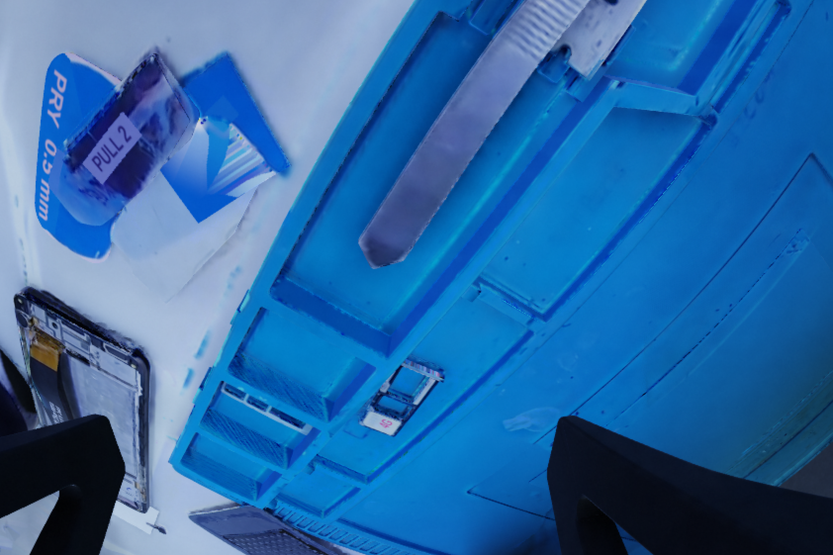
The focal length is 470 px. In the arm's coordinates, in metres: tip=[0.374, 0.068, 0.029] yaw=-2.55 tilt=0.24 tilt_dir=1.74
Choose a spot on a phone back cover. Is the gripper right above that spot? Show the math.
Phone back cover: pixel (270, 538)
Spot straight below the gripper: (371, 267)
Offset right in the picture ≈ -0.064 m
Offset up in the picture ≈ -0.190 m
Picture right, in the arm's axes = (cos(yaw), sin(yaw)) = (cos(-2.55), sin(-2.55)) = (-0.830, -0.558)
Picture up, in the arm's axes = (-sin(yaw), cos(yaw)) = (0.558, -0.830)
Move = offset right × picture right + offset up × picture up = -0.064 × (-0.830, -0.558) + (-0.190) × (0.558, -0.830) = (-0.053, 0.193) m
New position = tip + move = (0.374, 0.068) + (-0.053, 0.193) = (0.321, 0.261) m
Length of the move = √((-0.053)² + 0.193²) = 0.200 m
Lined up (within 0.02 m)? 0.200 ≥ 0.02, so no
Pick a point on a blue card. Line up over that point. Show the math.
Blue card: pixel (233, 143)
Spot straight below the gripper: (371, 267)
Offset right in the picture ≈ -0.038 m
Offset up in the picture ≈ 0.035 m
Picture right, in the arm's axes = (cos(yaw), sin(yaw)) = (cos(-2.55), sin(-2.55)) = (-0.830, -0.558)
Picture up, in the arm's axes = (-sin(yaw), cos(yaw)) = (0.558, -0.830)
Move = offset right × picture right + offset up × picture up = -0.038 × (-0.830, -0.558) + 0.035 × (0.558, -0.830) = (0.051, -0.008) m
New position = tip + move = (0.374, 0.068) + (0.051, -0.008) = (0.425, 0.060) m
Length of the move = √(0.051² + (-0.008)²) = 0.052 m
Lined up to begin with (within 0.02 m)? 0.052 ≥ 0.02, so no
